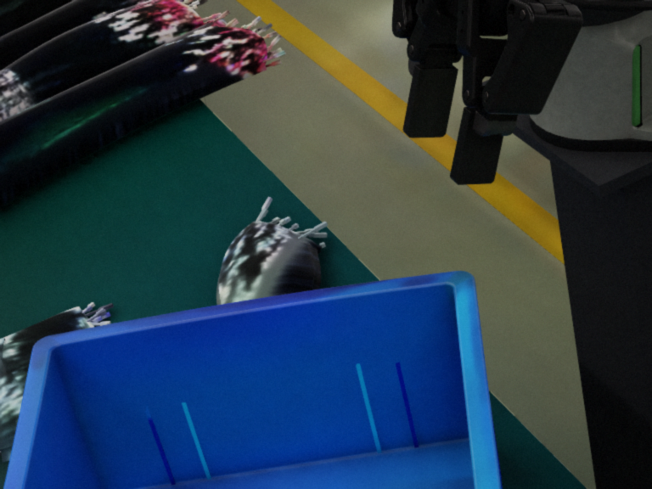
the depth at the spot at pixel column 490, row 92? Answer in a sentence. That's 2.4ft.
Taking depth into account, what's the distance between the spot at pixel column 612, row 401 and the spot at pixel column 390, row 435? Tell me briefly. Best guess: 1.5ft.
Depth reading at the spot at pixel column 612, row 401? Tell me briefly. Approximately 5.4ft.
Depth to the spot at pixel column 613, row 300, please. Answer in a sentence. The depth is 5.0ft.
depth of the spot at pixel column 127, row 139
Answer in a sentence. The spot at pixel column 127, row 139 sits about 5.9ft away.
